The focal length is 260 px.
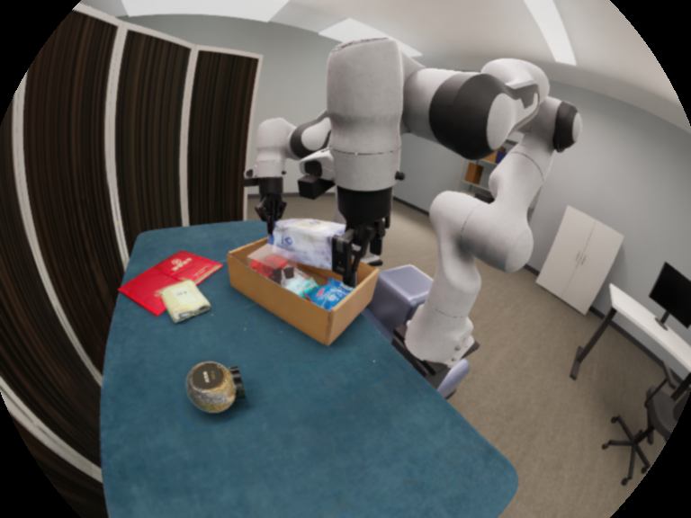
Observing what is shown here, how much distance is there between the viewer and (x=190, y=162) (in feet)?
4.475

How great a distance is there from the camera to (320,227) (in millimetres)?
690

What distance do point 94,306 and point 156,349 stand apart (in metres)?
0.743

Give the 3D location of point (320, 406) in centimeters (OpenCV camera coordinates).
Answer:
(-4.8, 28.8, 43.7)

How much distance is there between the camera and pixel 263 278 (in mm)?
611

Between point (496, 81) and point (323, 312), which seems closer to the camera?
point (496, 81)

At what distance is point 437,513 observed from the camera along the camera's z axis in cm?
25.0

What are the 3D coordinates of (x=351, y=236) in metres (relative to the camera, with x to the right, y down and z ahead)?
(0.008, -0.029, 0.333)

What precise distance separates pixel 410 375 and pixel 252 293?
0.467 meters

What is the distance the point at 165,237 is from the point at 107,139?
22.15 inches

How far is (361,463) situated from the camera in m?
0.340

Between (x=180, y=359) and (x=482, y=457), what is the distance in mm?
669

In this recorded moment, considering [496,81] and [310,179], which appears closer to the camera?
[496,81]

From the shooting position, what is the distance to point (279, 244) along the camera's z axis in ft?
2.374

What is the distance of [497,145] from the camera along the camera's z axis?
0.215m

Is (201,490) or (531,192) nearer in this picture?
(201,490)

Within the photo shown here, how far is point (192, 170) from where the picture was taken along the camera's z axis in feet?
4.590
